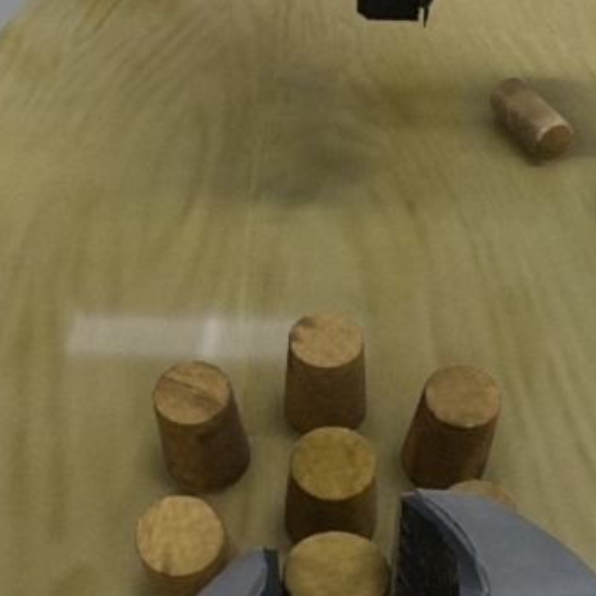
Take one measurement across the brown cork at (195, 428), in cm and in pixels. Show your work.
Actual size ≈ 1.9 cm
Opposite edges: (160, 437), (240, 417)
Apparent size = √((240 − 160)² + (437 − 417)²) = 82 px
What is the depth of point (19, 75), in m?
0.325
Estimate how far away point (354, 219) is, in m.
0.236
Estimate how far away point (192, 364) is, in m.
0.149
